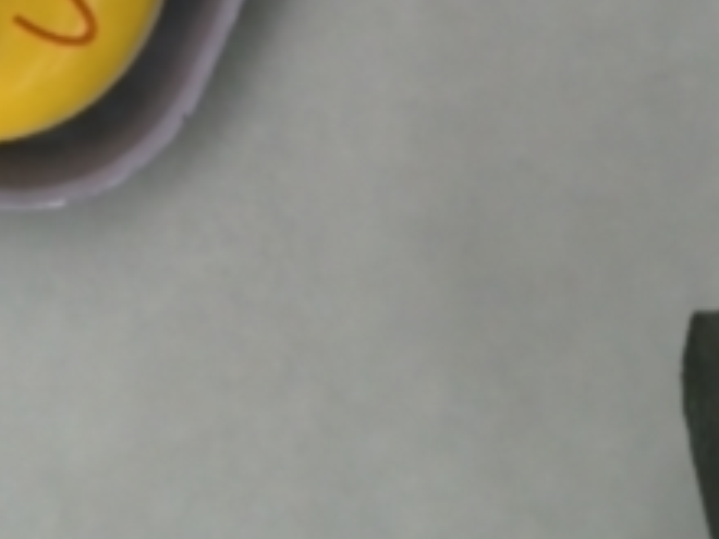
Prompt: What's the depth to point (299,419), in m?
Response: 0.269

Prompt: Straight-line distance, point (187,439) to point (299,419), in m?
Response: 0.019

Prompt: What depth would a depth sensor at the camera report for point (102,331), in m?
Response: 0.274

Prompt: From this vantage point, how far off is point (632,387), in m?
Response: 0.261

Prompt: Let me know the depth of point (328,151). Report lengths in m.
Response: 0.267

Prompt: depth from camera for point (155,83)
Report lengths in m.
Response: 0.268

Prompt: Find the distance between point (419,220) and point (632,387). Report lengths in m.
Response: 0.043

